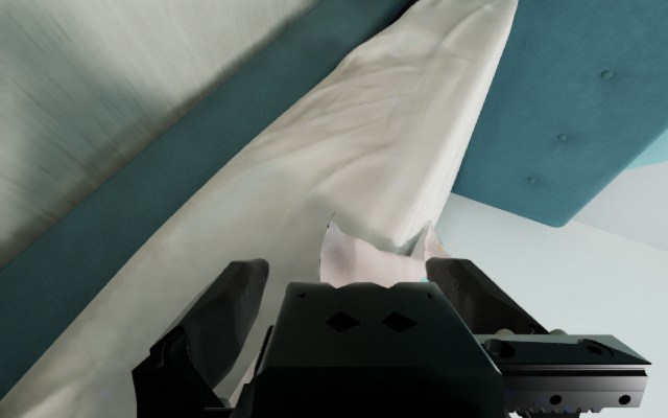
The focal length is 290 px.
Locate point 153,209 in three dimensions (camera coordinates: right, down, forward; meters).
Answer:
(-0.253, 0.001, 0.414)

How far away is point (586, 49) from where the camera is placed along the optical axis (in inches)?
30.52

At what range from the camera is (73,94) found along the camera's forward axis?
1.325 ft

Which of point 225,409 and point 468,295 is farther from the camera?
point 468,295

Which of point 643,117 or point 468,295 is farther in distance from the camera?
point 643,117

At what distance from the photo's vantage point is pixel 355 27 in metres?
0.65

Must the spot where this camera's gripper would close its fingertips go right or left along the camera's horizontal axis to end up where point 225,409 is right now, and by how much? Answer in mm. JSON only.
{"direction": "left", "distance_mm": 33}

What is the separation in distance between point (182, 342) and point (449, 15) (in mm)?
741

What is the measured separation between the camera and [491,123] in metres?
1.06

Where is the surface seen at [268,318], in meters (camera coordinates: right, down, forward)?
(-0.065, 0.109, 0.294)

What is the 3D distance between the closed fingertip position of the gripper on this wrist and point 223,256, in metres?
0.22

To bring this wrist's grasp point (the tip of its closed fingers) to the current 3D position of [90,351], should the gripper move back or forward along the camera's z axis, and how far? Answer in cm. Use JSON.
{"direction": "forward", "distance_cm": 12.6}

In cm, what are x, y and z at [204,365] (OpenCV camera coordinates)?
(-3.8, 4.6, 8.7)

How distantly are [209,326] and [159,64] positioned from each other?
545mm

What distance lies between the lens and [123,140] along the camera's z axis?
18.99 inches

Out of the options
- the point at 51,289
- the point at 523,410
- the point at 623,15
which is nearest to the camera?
the point at 523,410

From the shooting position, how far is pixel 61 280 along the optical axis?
1.197 feet

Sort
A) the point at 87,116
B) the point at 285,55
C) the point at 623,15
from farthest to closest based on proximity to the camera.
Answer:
the point at 623,15 → the point at 285,55 → the point at 87,116

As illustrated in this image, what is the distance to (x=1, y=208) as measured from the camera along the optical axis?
1.256 feet

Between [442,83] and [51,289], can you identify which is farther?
[442,83]

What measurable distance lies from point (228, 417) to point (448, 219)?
1.42m

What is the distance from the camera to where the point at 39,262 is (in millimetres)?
383

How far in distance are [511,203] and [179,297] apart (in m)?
1.38

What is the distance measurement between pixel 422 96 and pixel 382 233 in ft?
0.83

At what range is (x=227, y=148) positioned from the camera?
470mm

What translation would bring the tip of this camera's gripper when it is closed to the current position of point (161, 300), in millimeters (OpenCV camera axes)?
(-182, 64, 150)

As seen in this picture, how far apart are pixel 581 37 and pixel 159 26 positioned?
97.4 centimetres
